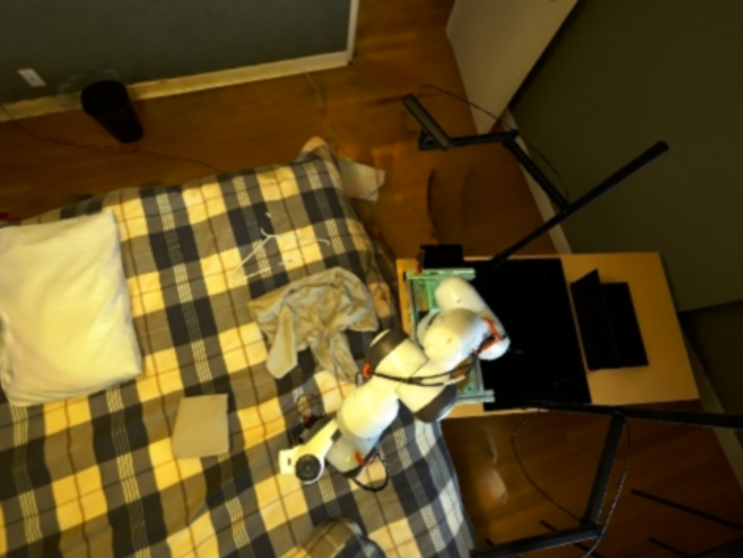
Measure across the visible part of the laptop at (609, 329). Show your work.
Actual size ≈ 33.9 cm
Endpoints: (596, 268), (618, 368)
Size in the image = √((618 − 596)² + (368 − 268)²) = 102 px
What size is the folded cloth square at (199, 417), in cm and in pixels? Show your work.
Actual size ≈ 20.2 cm
Endpoints: (199, 395), (200, 456)
Size in the image = √((200 − 199)² + (456 − 395)²) = 61 px
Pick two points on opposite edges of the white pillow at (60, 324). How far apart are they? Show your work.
Actual size ≈ 64.7 cm
Endpoints: (43, 223), (73, 398)
Size in the image = √((73 − 43)² + (398 − 223)²) = 178 px
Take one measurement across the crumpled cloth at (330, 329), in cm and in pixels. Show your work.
Actual size ≈ 42.8 cm
Endpoints: (270, 348), (376, 315)
Size in the image = √((376 − 270)² + (348 − 315)²) = 111 px
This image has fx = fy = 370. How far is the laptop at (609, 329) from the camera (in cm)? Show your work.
Depth = focal length × actual size ÷ size in the image = 370 × 33.9 ÷ 102 = 123.0 cm
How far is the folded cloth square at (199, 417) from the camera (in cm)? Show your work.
Depth = focal length × actual size ÷ size in the image = 370 × 20.2 ÷ 61 = 122.5 cm
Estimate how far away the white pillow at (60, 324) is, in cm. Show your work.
Depth = focal length × actual size ÷ size in the image = 370 × 64.7 ÷ 178 = 134.5 cm
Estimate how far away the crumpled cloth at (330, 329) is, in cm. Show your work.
Depth = focal length × actual size ÷ size in the image = 370 × 42.8 ÷ 111 = 142.7 cm
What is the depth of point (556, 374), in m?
1.425
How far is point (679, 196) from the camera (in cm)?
160.4
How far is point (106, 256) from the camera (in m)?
1.382
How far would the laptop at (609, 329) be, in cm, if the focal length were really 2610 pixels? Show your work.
Depth = focal length × actual size ÷ size in the image = 2610 × 33.9 ÷ 102 = 867.4 cm
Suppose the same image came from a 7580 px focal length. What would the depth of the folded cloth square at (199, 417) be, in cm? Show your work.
Depth = focal length × actual size ÷ size in the image = 7580 × 20.2 ÷ 61 = 2510.1 cm
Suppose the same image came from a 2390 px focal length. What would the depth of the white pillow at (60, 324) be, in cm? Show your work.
Depth = focal length × actual size ÷ size in the image = 2390 × 64.7 ÷ 178 = 868.7 cm
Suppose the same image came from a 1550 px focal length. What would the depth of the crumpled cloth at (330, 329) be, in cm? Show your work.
Depth = focal length × actual size ÷ size in the image = 1550 × 42.8 ÷ 111 = 597.7 cm
